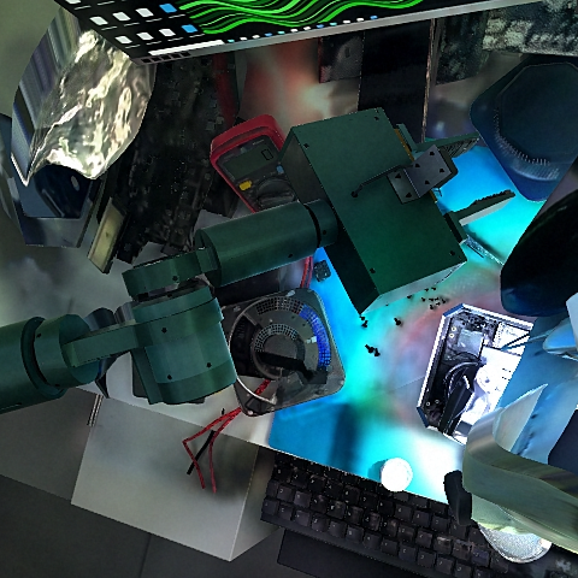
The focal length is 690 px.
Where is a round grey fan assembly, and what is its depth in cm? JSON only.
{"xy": [282, 359], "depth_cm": 71.7}
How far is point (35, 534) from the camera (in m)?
1.679
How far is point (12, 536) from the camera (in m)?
1.694
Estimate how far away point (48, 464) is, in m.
0.906
